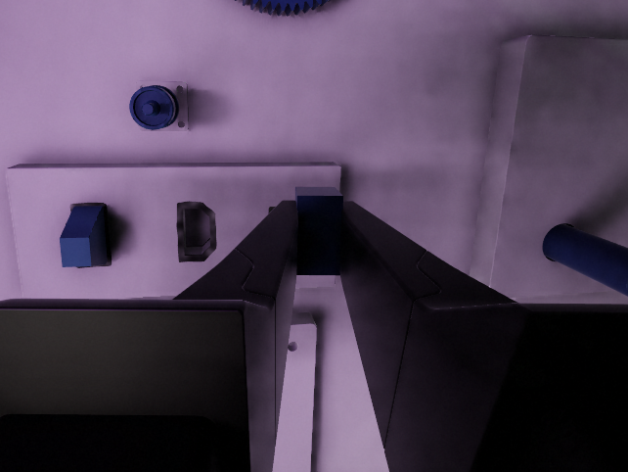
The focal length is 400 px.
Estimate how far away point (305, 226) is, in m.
0.102
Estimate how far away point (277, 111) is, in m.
0.151
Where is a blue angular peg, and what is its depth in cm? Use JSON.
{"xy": [79, 252], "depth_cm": 12.6}
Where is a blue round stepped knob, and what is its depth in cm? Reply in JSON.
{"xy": [151, 99], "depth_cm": 11.8}
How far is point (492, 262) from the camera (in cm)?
16.6
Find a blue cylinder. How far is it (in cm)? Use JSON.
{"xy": [602, 261], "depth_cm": 14.3}
